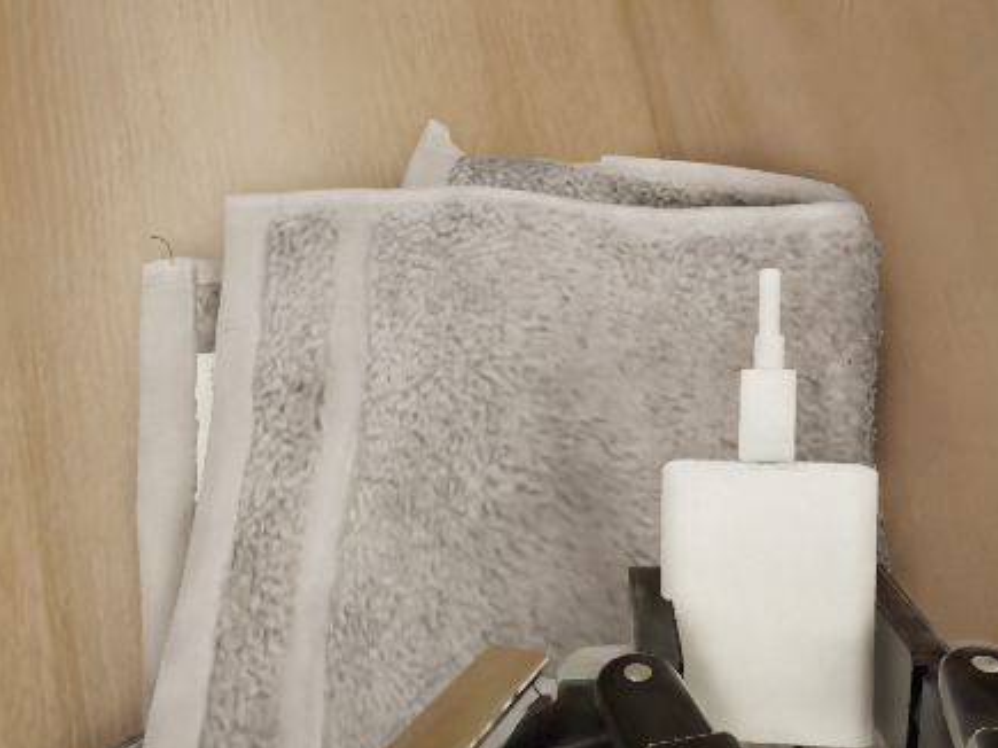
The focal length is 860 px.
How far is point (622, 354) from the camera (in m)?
0.214
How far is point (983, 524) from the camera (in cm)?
22.5
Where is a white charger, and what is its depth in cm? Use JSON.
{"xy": [790, 567], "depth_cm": 14.7}
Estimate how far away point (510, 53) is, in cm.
24.2
